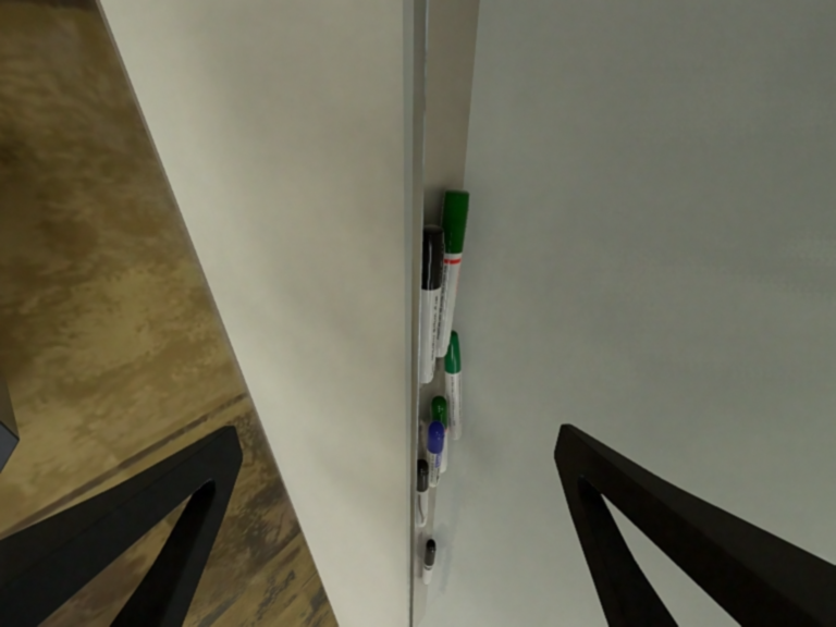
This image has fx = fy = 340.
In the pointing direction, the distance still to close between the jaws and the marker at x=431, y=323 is 0.152 meters.
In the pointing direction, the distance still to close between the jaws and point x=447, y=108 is 0.160 meters.
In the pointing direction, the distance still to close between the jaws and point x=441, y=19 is 0.146 meters.
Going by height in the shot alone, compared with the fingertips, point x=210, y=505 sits lower.
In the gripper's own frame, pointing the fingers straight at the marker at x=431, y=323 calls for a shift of 0.020 meters to the right and 0.036 meters down.
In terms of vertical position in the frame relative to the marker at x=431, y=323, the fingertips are further down.
